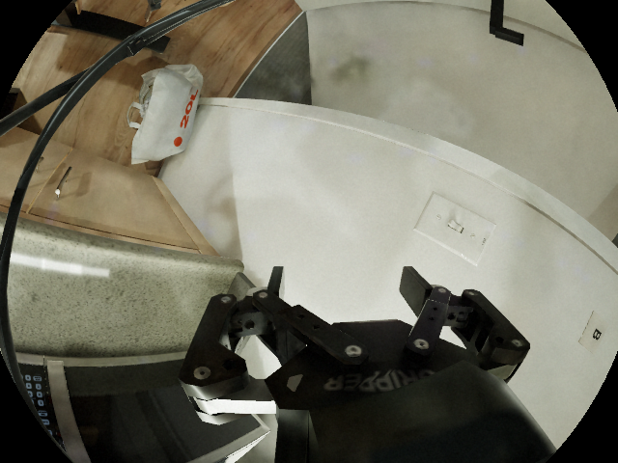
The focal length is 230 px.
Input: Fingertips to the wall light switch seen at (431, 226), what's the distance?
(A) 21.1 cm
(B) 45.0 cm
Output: A
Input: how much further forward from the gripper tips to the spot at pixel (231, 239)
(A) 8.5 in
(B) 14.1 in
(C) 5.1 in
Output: B
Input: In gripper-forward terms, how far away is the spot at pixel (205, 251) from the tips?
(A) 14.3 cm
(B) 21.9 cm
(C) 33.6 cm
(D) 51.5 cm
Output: C
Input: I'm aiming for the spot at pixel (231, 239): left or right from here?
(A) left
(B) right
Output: A
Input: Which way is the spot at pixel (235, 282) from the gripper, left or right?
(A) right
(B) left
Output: B
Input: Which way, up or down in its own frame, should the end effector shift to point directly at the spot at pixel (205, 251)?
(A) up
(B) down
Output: B
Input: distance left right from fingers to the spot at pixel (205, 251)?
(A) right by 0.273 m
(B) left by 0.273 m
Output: B
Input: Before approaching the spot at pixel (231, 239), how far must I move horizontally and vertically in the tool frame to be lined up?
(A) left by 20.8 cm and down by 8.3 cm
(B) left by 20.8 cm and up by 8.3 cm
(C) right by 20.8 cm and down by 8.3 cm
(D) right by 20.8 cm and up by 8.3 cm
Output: A
